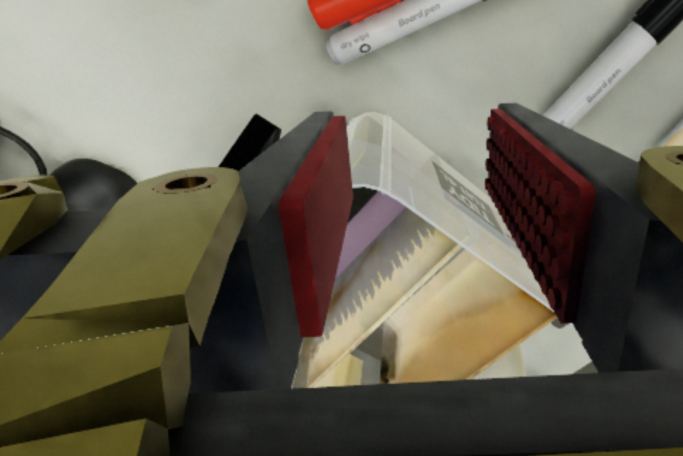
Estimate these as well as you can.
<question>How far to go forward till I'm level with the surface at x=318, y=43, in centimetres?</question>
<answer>16.4 cm</answer>
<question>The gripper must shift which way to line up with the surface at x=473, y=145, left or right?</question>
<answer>Right</answer>
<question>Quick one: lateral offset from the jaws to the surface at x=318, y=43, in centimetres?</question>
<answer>Left: 4.8 cm</answer>
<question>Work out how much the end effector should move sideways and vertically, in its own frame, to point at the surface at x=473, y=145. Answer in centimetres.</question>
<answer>Right: 4.6 cm; down: 4.3 cm</answer>
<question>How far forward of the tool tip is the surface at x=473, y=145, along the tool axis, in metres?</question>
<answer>0.175 m</answer>
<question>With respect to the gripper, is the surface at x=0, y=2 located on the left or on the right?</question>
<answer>Left</answer>
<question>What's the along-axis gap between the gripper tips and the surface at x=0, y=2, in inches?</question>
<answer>6.3 in</answer>
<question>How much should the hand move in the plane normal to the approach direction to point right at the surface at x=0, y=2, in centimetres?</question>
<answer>Left: 21.1 cm; up: 3.9 cm</answer>
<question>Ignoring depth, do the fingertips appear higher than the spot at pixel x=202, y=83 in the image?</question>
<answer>No</answer>
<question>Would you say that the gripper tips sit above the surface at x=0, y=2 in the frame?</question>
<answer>No</answer>
